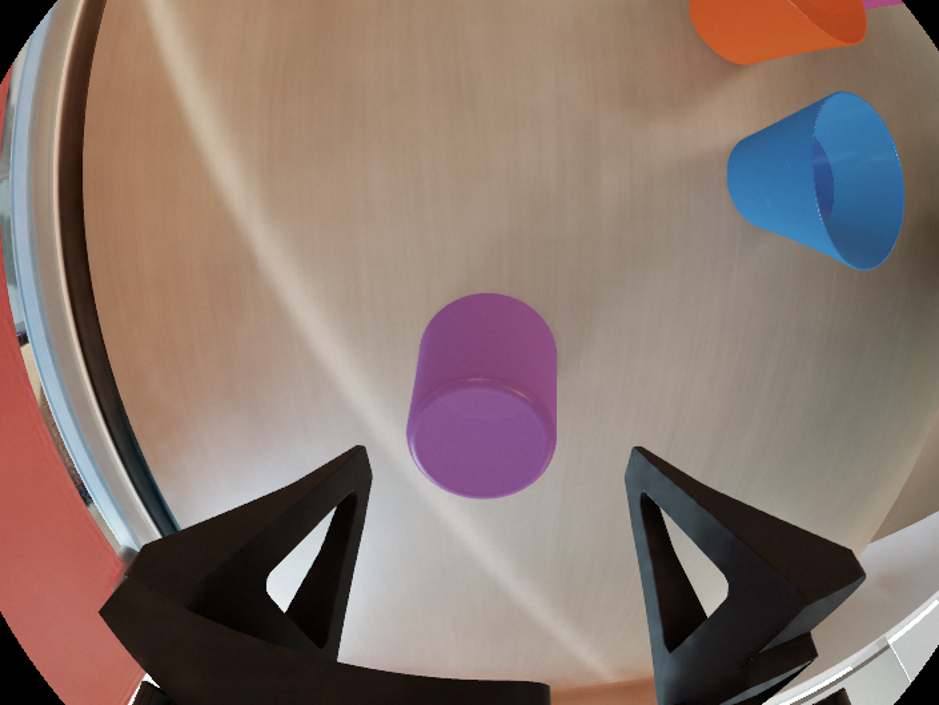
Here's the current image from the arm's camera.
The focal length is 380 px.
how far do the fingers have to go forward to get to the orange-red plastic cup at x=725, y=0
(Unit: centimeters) 7.6 cm
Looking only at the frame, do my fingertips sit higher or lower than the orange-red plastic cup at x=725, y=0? Lower
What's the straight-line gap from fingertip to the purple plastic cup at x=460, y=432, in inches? 1.0 in
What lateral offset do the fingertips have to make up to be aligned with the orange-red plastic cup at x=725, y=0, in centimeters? 10.7 cm right
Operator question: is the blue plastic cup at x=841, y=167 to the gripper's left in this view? No
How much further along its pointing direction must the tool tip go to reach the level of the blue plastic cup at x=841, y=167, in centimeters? 7.0 cm
